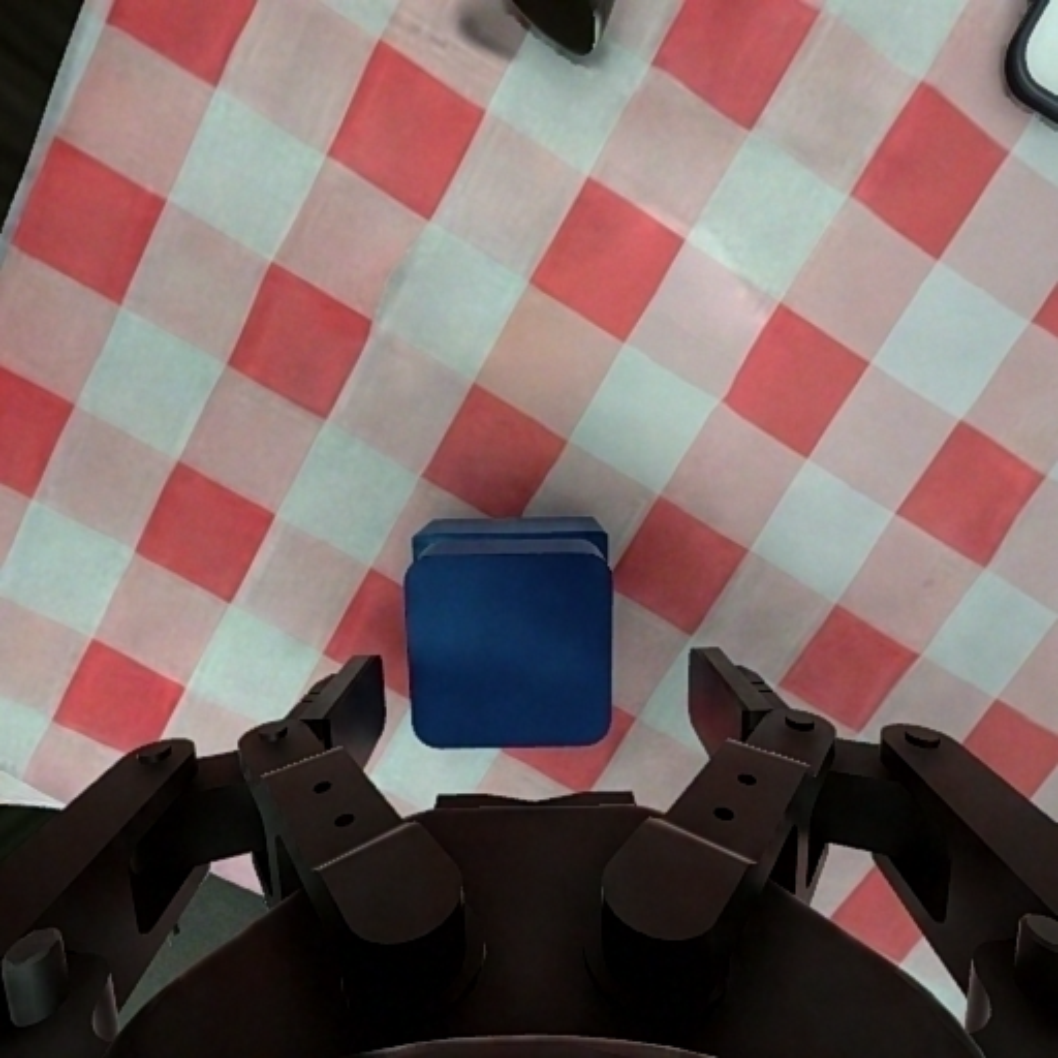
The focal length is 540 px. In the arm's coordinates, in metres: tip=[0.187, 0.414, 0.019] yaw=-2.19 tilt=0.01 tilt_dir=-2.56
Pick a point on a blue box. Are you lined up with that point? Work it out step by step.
Blue box: at (536, 647)
Spot straight below the gripper: (535, 667)
Error right in the picture ≈ 0.001 m
Error up in the picture ≈ 0.006 m
Picture right, in the arm's axes = (cos(yaw), sin(yaw)) = (cos(-2.19), sin(-2.19)) = (-0.580, -0.814)
Picture up, in the arm's axes = (-sin(yaw), cos(yaw)) = (0.814, -0.580)
Move = error right · picture right + error up · picture up = 0.001 · (-0.580, -0.814) + 0.006 · (0.814, -0.580) = (0.004, -0.004) m
Target = tip + move = (0.187, 0.414) + (0.004, -0.004) = (0.191, 0.410) m
Length of the move = √(0.004² + (-0.004)²) = 0.006 m
Lined up (within 0.02 m)? 0.006 < 0.02, so yes
